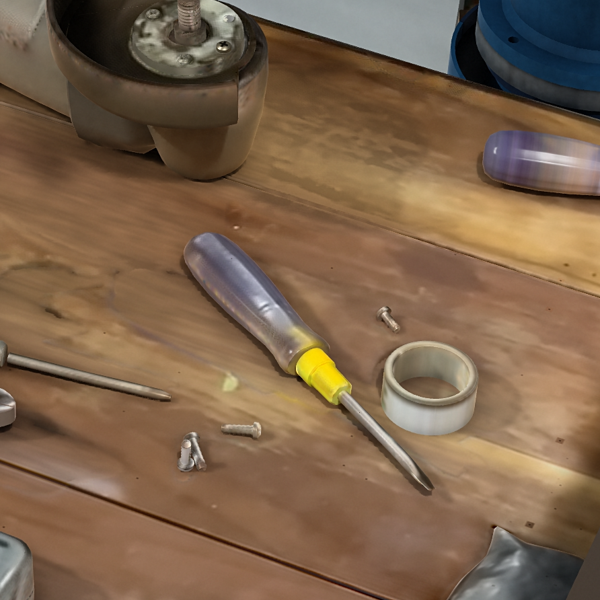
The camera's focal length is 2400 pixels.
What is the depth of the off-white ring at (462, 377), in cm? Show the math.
Physical size ≈ 3.9 cm
Edge pixels: (382, 382), (476, 393)
Apparent size = sqrt((476 - 382)^2 + (393 - 382)^2) = 95 px
Depth = focal length * physical size / apparent size = 2400 * 3.9 / 95 = 98.5 cm
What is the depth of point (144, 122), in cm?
103.2
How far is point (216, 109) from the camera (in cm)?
102.5
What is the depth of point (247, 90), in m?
1.068
